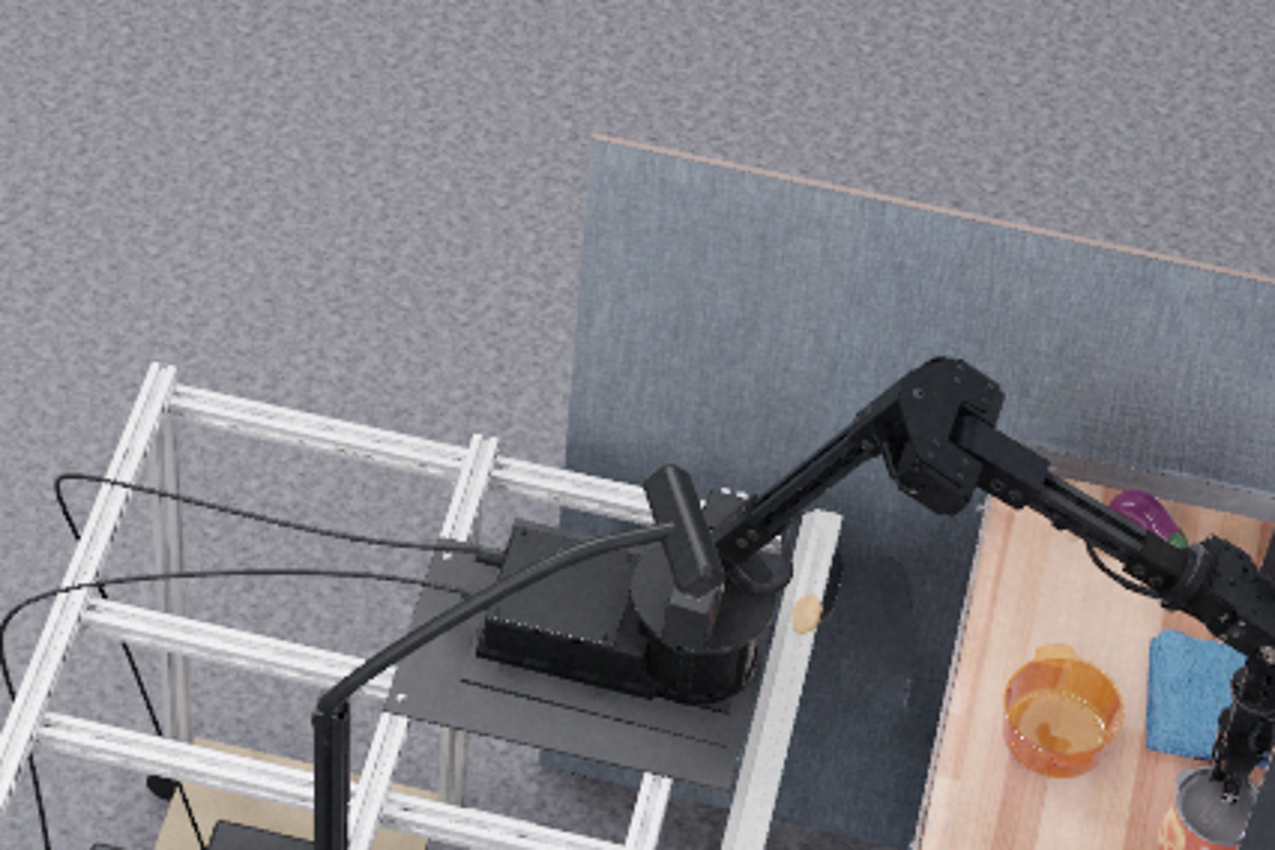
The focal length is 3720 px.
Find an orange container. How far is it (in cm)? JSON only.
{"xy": [1049, 725], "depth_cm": 269.8}
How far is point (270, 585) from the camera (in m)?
3.476
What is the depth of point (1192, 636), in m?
2.759
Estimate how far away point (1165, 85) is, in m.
3.949
